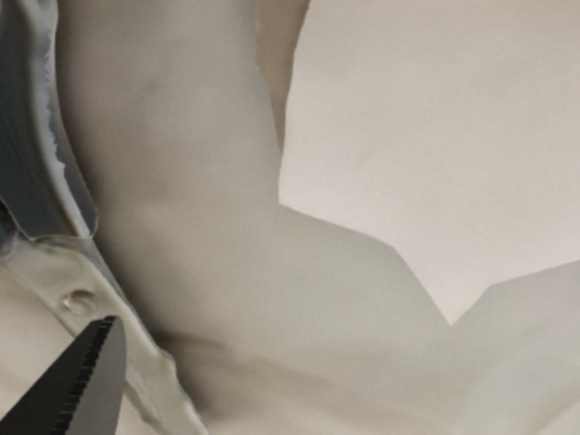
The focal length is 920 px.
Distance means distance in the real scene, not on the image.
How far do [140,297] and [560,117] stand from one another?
9.3 centimetres

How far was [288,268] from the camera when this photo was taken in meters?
0.167

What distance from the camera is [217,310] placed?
6.94 inches

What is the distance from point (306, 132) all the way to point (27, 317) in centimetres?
9.0

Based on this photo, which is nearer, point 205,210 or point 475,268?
point 475,268

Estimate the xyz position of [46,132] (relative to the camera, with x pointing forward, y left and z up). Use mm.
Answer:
(135, 36, 12)

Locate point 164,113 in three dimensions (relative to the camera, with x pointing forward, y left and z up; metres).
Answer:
(0.143, 0.019, 0.016)

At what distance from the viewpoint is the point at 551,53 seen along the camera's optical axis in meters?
0.102

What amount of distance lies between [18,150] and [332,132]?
0.172 ft

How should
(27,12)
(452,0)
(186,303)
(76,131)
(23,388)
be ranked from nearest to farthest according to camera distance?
(452,0)
(27,12)
(76,131)
(186,303)
(23,388)

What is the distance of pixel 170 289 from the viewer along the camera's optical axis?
6.79 inches

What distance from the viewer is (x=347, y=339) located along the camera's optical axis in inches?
7.16

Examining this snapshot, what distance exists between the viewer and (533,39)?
0.101m

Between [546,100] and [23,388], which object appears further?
[23,388]

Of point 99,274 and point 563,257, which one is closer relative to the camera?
point 563,257

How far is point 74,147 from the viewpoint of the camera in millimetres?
148

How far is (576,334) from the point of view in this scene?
179 millimetres

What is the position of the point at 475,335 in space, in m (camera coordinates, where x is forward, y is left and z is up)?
(0.180, -0.036, -0.023)

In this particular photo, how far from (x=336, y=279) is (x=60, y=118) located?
0.059 meters

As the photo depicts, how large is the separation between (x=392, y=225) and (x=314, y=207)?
0.011m

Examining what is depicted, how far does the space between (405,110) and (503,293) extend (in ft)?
0.240

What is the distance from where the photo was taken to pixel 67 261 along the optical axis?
0.158 m

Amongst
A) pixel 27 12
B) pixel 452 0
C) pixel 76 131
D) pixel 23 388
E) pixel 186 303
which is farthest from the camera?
pixel 23 388
